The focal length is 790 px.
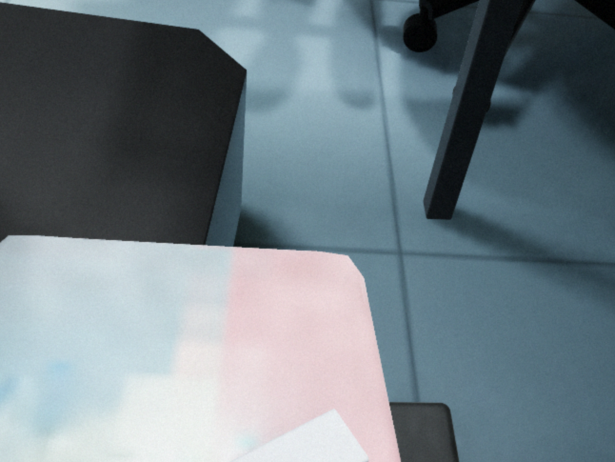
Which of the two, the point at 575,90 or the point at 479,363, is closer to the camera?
the point at 479,363

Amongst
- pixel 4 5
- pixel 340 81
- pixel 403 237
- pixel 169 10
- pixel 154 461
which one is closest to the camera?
pixel 154 461

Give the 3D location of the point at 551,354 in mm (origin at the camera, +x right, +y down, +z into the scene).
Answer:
(285, 144, 912)

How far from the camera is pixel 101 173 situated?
0.709 metres

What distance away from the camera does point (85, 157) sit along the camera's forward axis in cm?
72.1

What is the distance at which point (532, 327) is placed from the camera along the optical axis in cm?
93.7

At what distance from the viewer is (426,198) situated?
1.041 m

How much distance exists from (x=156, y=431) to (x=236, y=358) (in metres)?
0.024

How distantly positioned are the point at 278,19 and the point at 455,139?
0.513 metres

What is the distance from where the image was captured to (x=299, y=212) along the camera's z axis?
1030mm

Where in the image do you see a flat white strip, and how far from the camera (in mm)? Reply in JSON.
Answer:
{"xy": [284, 456], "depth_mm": 163}

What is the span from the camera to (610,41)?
1385mm

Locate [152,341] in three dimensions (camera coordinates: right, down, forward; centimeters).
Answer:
(-3.5, 2.5, 18.1)

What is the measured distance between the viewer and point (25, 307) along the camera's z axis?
0.185m

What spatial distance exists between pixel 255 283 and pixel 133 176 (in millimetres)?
538

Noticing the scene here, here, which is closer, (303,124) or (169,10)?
(303,124)

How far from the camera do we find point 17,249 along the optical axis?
0.196 m

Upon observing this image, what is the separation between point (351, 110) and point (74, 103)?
50.8 centimetres
